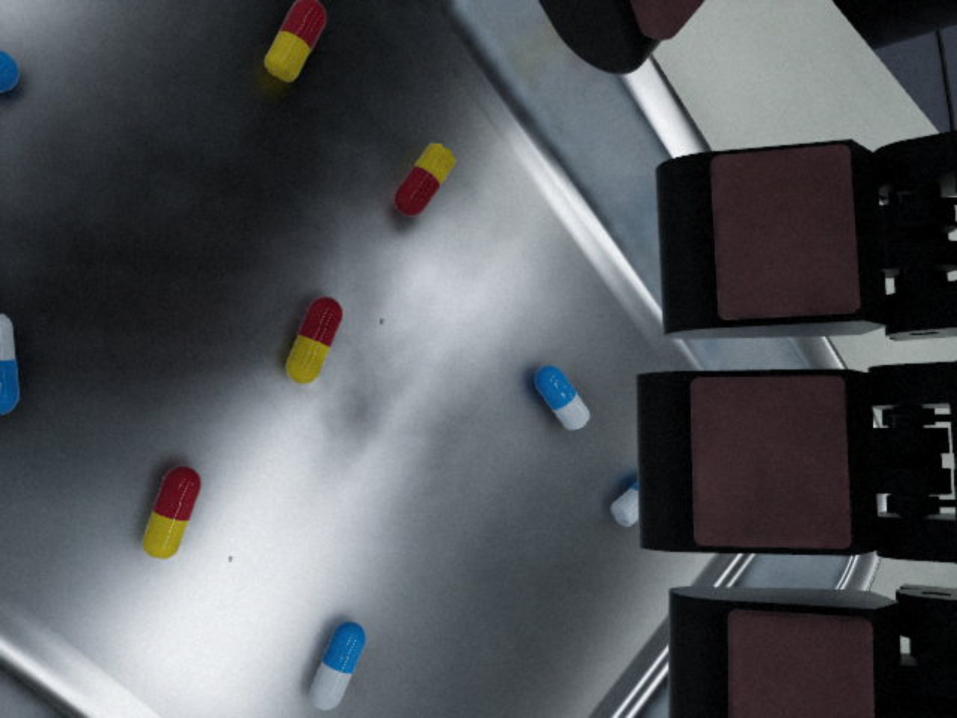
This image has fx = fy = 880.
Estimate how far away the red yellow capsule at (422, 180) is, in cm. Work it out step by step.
True size ≈ 1.8 cm
Edges: (400, 213), (446, 148)
Size in the image = √((446 - 400)² + (213 - 148)²) = 80 px
Distance from the camera = focal length × true size / size in the image = 880 × 1.8 / 80 = 19.8 cm
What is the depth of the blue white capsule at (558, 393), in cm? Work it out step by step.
True size ≈ 1.8 cm
Edges: (540, 368), (582, 426)
Size in the image = √((582 - 540)² + (426 - 368)²) = 72 px
Distance from the camera = focal length × true size / size in the image = 880 × 1.8 / 72 = 22.0 cm
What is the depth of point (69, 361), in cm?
17.2
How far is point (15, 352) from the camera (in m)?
0.168
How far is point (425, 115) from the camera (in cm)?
20.3
